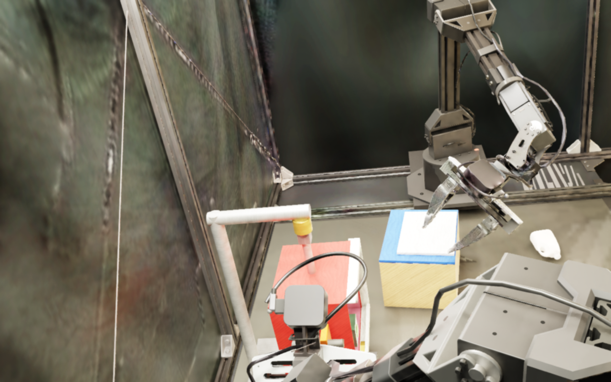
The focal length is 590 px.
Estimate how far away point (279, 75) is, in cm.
141.3
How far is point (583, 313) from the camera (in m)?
0.337
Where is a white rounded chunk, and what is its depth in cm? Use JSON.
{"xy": [547, 239], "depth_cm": 113.1}
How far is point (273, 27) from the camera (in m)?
1.357
